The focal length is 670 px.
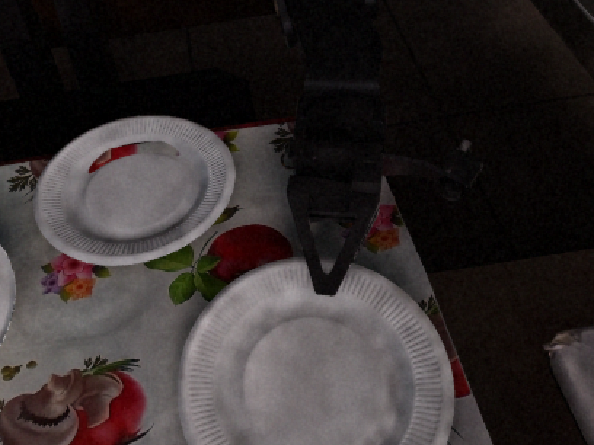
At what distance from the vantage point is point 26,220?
1.923 ft

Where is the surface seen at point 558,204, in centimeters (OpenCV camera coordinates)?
(55.3, -4.1, 149.6)

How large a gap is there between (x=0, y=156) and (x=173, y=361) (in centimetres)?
95.9

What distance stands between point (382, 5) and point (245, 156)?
1531 mm

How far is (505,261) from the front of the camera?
1405 millimetres

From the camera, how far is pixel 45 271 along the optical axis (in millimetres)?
549

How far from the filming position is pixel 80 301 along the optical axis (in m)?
0.530

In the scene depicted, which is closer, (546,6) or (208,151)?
(208,151)

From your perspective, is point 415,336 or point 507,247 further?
point 507,247

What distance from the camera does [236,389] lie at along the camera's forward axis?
18.54 inches

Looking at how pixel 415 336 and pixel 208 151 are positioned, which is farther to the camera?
pixel 208 151

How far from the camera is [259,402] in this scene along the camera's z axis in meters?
0.464

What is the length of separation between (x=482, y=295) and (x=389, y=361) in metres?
0.917

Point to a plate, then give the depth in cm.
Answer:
(358, 419), 45.7 cm

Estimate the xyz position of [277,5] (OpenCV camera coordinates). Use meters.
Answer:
(-0.016, -0.174, 0.531)

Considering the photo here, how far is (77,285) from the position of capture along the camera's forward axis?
54.0 centimetres

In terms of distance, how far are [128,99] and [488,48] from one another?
1.013 meters

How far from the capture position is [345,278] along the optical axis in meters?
0.499
